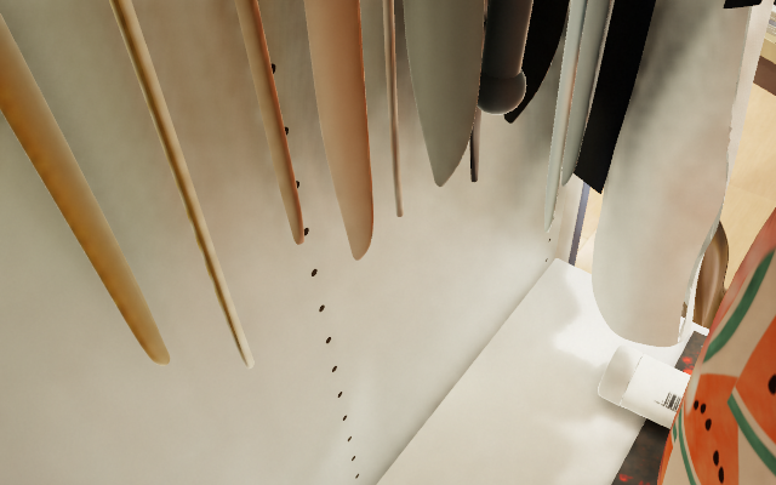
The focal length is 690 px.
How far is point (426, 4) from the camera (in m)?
0.304
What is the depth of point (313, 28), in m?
0.254
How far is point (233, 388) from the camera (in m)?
0.359
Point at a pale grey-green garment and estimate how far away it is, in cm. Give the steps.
Position in the image: (581, 62)
Edge pixels: (555, 111), (586, 118)
Size in the image = sqrt((586 - 555)^2 + (118 - 111)^2) = 32 px
True size ≈ 2.4 cm
Distance from the camera = focal length * true size / size in the image = 690 * 2.4 / 32 = 51.8 cm
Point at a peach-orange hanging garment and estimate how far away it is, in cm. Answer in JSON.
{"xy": [336, 23], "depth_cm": 22.0}
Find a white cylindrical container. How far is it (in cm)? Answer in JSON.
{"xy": [620, 380], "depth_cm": 61.2}
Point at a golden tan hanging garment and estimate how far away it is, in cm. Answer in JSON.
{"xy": [127, 298], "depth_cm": 20.0}
